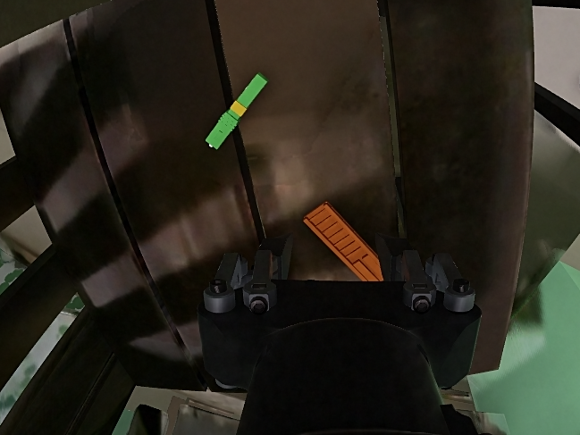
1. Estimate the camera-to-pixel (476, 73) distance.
18.8 centimetres
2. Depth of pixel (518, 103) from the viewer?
19.2 centimetres
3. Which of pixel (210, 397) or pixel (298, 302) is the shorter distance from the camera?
Pixel (298, 302)
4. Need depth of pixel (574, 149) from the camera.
52.2 centimetres
